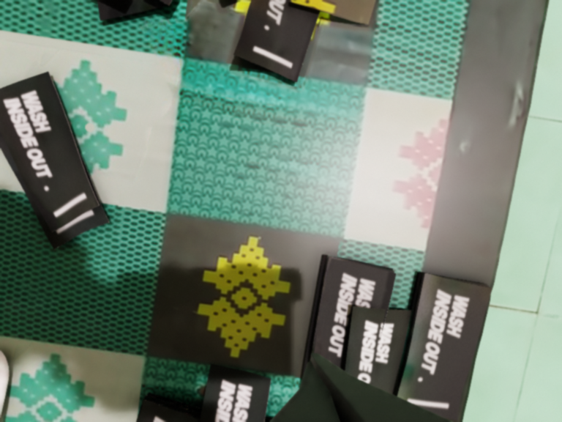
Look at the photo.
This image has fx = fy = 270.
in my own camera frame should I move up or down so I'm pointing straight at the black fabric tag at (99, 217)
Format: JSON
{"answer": "up"}

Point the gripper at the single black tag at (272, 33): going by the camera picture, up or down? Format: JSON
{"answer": "up"}

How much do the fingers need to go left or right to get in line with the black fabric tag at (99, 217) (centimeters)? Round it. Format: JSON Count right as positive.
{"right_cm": -12}

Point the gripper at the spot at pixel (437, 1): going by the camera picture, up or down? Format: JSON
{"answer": "up"}

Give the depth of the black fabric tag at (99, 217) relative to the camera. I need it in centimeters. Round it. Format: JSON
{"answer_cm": 17}

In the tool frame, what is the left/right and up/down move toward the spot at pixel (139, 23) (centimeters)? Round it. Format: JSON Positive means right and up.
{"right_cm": -10, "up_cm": 17}

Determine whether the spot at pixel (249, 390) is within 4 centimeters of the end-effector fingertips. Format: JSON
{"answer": false}

